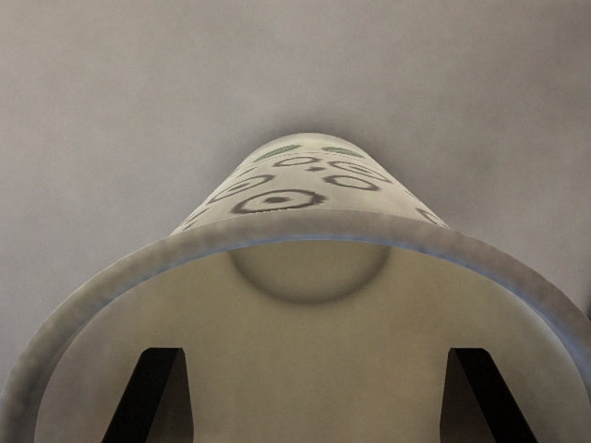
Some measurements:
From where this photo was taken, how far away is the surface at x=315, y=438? 14 cm
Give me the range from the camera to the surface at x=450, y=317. 13 cm
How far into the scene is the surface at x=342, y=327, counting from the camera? 17 cm
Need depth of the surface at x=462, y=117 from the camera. 17 cm
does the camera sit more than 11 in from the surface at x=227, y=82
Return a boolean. False
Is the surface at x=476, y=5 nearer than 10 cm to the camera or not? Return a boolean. False
